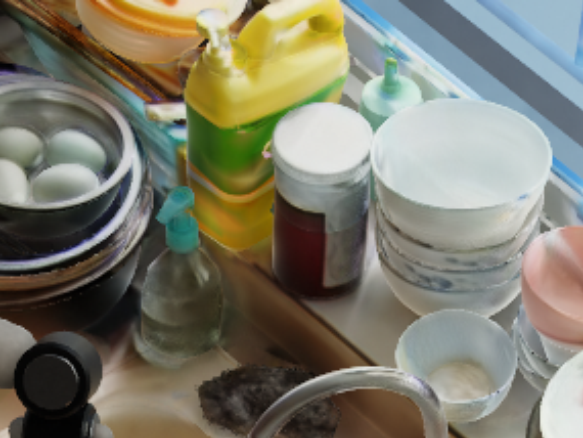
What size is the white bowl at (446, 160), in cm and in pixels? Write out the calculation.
Actual size: about 15.4 cm
Edges: (372, 173), (550, 173)
Size in the image = 550 - 372 = 178 px
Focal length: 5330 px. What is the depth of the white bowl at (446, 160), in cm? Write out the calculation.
Distance = focal length * actual size / size in the image = 5330 * 15.4 / 178 = 461.1 cm
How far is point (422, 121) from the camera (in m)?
4.684
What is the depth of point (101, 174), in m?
4.802
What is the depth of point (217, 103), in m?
4.629
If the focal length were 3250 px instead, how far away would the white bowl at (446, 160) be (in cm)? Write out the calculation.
Distance = focal length * actual size / size in the image = 3250 * 15.4 / 178 = 281.2 cm
